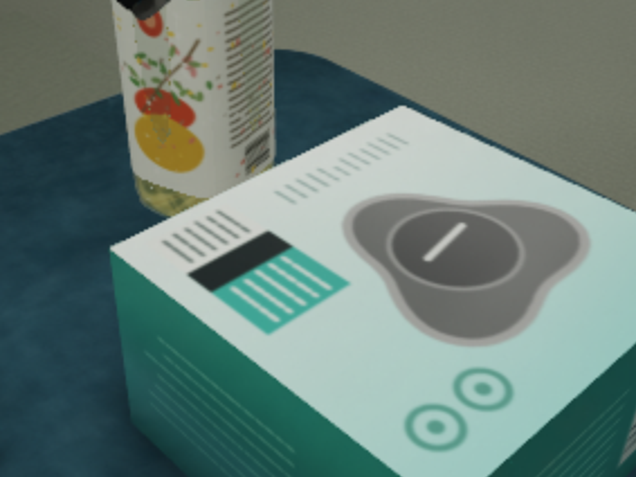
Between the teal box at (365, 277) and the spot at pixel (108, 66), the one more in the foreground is the teal box at (365, 277).
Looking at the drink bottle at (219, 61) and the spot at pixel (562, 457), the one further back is the drink bottle at (219, 61).
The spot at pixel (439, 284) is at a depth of three hundred twenty-nine millimetres.
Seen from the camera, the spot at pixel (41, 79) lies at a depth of two thousand two hundred twenty-three millimetres.
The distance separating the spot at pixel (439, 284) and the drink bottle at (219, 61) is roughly one hundred thirty-one millimetres.
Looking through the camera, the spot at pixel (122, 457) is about three hundred eighty-two millimetres away.
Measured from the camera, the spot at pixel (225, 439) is three hundred thirty-four millimetres away.
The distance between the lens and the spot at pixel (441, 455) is two hundred sixty-six millimetres.
